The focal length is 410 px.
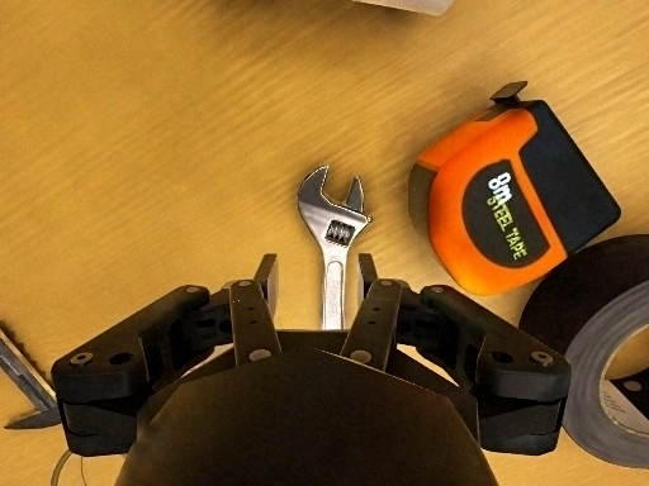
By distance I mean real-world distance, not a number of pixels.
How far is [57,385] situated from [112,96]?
0.556 ft

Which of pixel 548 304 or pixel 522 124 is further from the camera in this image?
pixel 548 304

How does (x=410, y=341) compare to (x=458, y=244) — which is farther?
(x=458, y=244)

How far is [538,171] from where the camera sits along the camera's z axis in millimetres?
181

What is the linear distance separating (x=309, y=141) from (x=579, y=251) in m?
0.172

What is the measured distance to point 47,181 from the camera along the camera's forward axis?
0.235 meters

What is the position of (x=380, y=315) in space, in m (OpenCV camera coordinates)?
(0.017, 0.022, 0.124)

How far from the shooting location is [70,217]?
24.2cm

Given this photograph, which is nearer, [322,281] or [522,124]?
[522,124]

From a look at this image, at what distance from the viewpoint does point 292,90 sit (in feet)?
0.713

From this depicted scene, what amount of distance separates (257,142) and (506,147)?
0.127m

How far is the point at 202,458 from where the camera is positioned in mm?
52

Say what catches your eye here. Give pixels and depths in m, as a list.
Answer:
- silver adjustable wrench (318,214): 0.228 m
- orange measuring tape (497,224): 0.187 m
- metal caliper (43,395): 0.278 m

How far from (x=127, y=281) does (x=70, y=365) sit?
0.521 feet

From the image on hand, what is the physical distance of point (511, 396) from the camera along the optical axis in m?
0.106

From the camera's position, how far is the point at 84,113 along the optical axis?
223mm

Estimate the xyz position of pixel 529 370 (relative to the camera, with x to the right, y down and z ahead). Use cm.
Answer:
(5.2, 3.3, 10.4)

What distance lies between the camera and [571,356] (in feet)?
0.692
